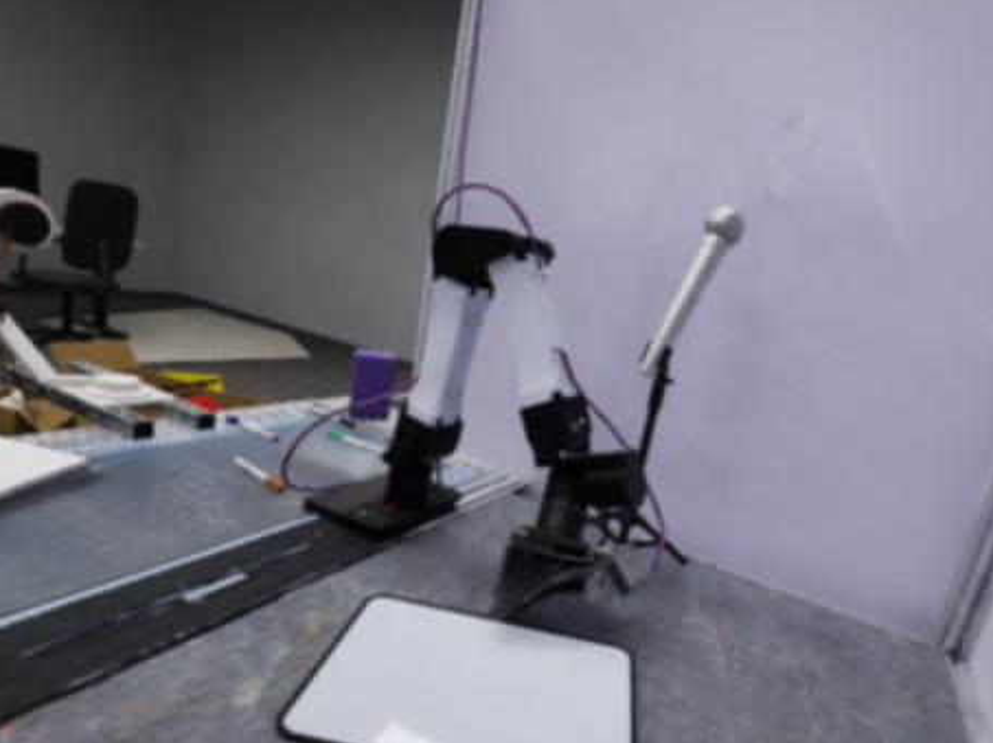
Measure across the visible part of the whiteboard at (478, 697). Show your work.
Physical span ~ 30.0 cm
Edges: (318, 662), (635, 733)
Apparent span = sqrt((635 - 318)**2 + (733 - 662)**2) = 325 px
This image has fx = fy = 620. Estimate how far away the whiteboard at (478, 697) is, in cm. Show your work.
Distance from the camera = focal length * physical span / apparent span = 620 * 30.0 / 325 = 57.2 cm
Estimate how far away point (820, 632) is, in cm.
83.5
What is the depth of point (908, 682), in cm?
75.6
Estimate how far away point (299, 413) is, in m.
1.311
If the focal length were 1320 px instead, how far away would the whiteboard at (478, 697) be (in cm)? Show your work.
Distance from the camera = focal length * physical span / apparent span = 1320 * 30.0 / 325 = 121.8 cm
